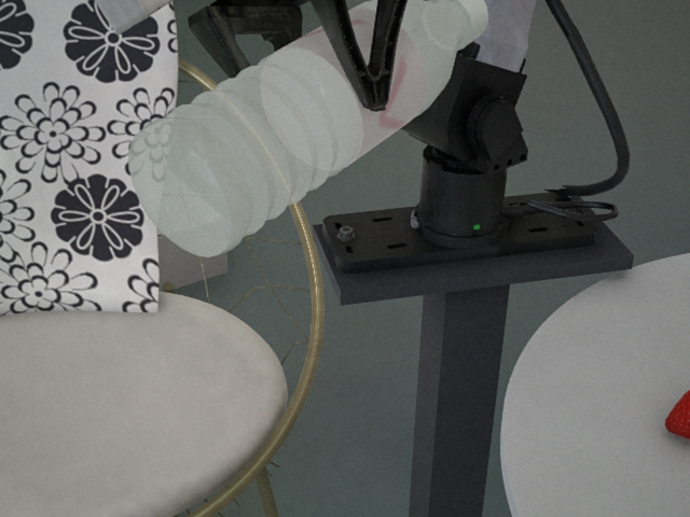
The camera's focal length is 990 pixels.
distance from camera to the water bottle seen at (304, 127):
17.3 inches.
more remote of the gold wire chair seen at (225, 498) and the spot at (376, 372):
The spot at (376, 372).
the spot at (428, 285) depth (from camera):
27.7 inches.
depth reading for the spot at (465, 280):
27.9 inches.
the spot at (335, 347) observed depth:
70.9 inches.
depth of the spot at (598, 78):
26.7 inches.
